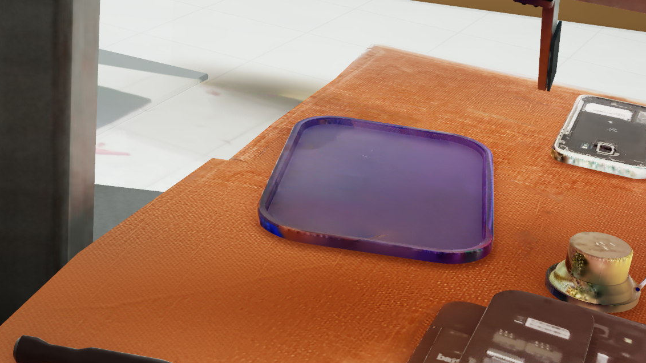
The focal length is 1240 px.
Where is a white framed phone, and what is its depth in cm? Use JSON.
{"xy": [588, 139], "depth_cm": 91.0}
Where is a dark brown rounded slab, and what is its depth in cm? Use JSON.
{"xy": [543, 333], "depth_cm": 61.1}
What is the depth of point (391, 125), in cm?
89.7
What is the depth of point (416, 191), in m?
0.805
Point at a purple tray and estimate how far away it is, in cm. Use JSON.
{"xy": [352, 194], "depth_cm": 79.1}
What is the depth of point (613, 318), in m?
0.646
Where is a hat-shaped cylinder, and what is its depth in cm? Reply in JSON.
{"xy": [584, 273], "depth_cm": 68.9}
